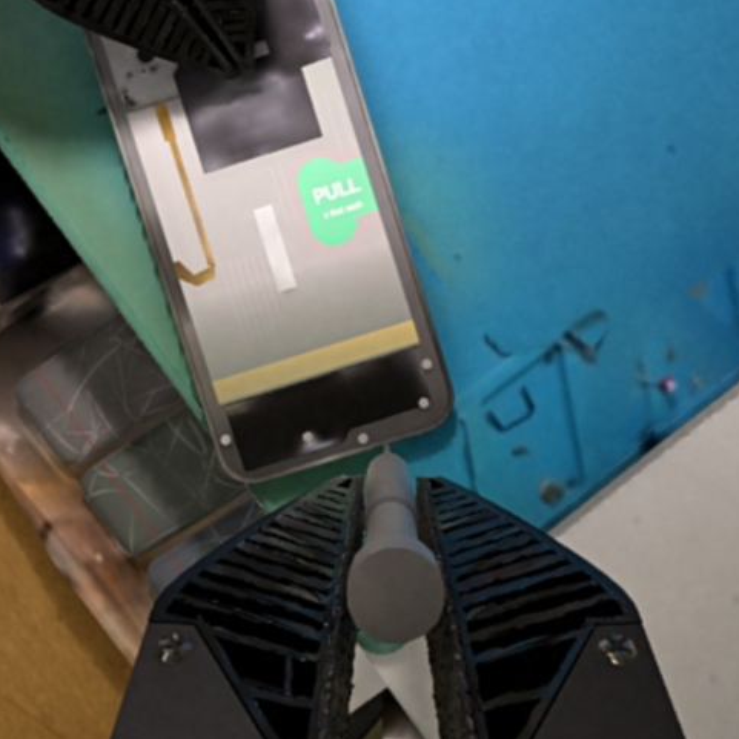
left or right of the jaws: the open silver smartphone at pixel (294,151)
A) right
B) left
B
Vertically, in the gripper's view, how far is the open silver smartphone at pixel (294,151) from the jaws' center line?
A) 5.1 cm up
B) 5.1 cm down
A
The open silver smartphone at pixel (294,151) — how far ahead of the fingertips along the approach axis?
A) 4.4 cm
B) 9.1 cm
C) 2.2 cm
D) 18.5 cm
B
